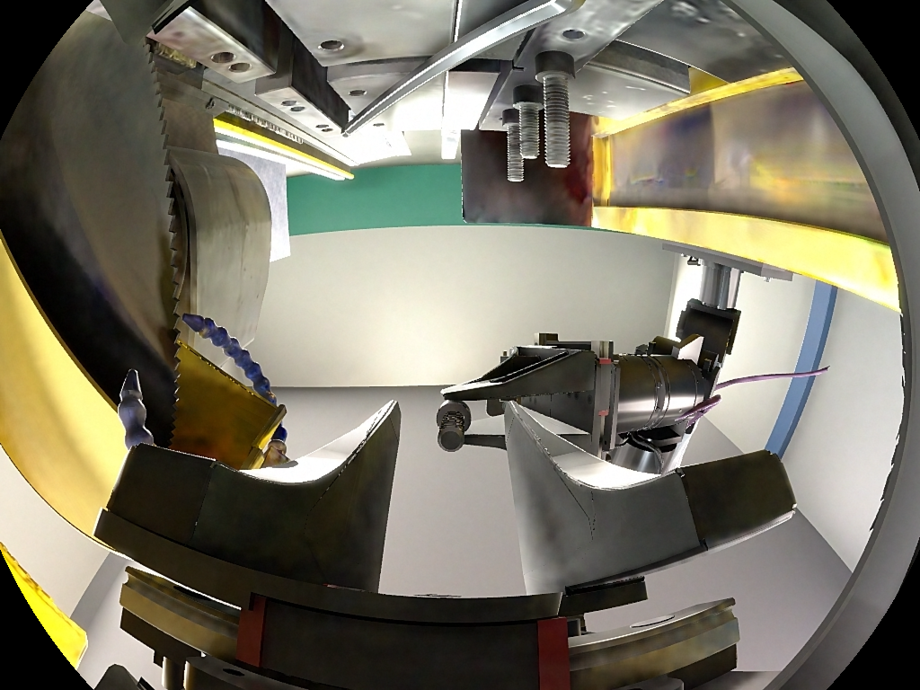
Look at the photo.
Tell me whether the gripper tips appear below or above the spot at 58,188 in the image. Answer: The gripper tips appear below the spot at 58,188 in the image.
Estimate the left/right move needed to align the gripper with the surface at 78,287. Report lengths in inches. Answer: 9.6 inches to the left to line up with the surface at 78,287.
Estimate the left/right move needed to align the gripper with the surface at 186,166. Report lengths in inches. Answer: 10.6 inches to the left to line up with the surface at 186,166.
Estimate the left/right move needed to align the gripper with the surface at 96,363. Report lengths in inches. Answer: 9.7 inches to the left to line up with the surface at 96,363.
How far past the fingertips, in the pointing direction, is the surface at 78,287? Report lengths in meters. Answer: 0.031 meters along the approach axis.
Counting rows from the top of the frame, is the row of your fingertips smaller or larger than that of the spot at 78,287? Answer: The row number is larger for the fingertips.
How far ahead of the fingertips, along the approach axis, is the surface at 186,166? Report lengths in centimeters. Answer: Still 21.2 centimeters.
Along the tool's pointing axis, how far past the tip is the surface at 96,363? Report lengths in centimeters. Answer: Something like 0.8 centimeters.
